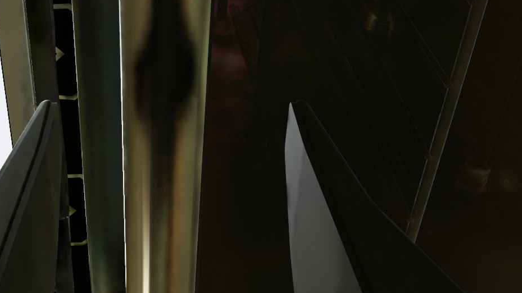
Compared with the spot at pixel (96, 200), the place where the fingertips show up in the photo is higher.
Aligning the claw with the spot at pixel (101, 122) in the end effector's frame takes 1.7 cm left and 2.7 cm down.
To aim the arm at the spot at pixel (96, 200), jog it 2.0 cm left and 5.3 cm down.
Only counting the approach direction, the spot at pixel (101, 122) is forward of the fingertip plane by 4.0 cm.
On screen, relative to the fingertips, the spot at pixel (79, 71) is higher.
